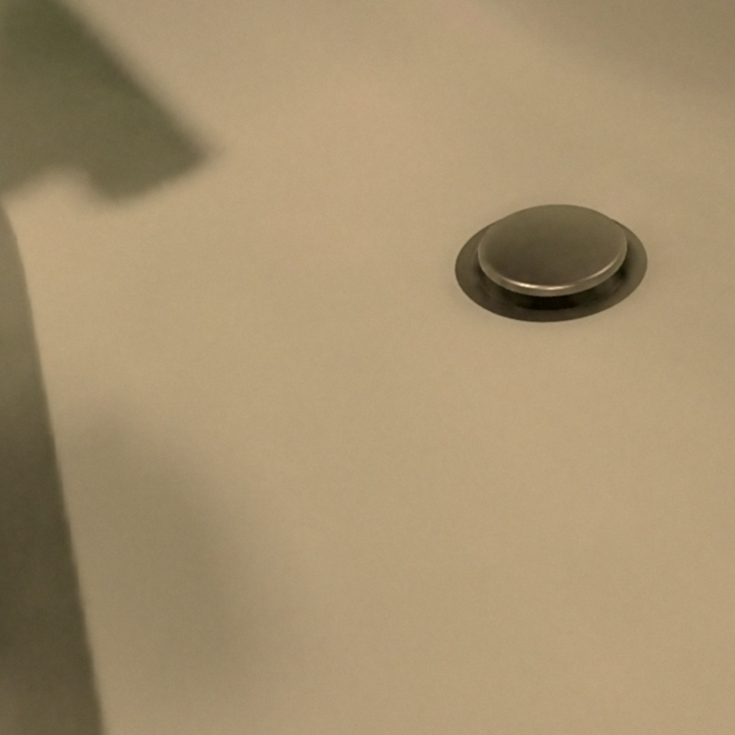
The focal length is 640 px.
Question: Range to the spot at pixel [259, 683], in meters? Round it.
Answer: 0.13

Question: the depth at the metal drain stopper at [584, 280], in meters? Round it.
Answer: 0.21

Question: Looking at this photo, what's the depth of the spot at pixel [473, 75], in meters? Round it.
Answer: 0.30

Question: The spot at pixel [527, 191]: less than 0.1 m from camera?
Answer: No.

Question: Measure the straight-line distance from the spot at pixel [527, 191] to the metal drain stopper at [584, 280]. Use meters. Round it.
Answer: 0.06

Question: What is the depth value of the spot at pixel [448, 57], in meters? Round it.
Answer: 0.32

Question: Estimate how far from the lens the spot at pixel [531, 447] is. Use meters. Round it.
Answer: 0.16

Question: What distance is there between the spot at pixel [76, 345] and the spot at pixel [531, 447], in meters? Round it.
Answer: 0.15

